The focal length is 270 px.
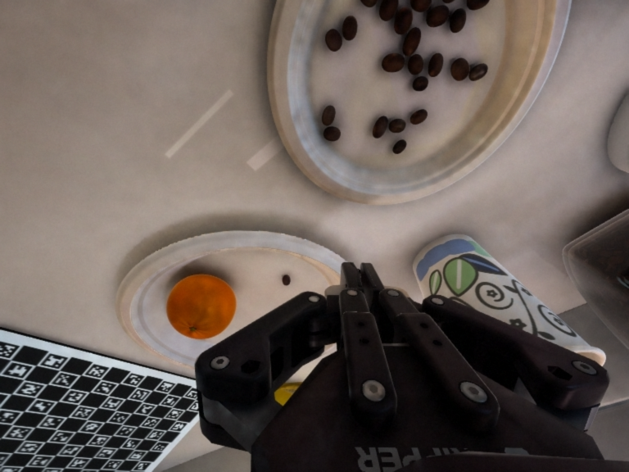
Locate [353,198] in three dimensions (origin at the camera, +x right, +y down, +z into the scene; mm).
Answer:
(26, -25, 184)

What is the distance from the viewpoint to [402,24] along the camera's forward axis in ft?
0.433

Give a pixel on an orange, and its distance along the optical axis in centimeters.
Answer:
(201, 305), 20.3 centimeters

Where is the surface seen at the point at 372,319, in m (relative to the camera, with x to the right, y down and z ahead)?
(0.021, 0.030, 0.098)

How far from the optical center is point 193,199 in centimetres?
18.8

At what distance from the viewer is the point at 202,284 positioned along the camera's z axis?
0.692 feet

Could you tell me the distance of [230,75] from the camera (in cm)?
14.3

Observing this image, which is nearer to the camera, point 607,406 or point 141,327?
point 141,327

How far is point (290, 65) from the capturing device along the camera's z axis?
13.0 centimetres

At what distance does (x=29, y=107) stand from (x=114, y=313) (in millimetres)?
185

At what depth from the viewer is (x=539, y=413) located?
7.3 cm

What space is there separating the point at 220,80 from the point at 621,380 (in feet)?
1.617

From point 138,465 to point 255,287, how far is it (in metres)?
0.357

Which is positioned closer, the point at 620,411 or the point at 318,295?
the point at 318,295

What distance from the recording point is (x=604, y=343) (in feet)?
1.086

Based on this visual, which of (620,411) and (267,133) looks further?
(620,411)

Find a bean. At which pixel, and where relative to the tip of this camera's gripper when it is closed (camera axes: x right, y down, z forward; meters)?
[408, 48], offset (0.022, -0.122, -0.033)

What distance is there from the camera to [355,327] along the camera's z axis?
0.306 ft

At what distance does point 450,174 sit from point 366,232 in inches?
3.03
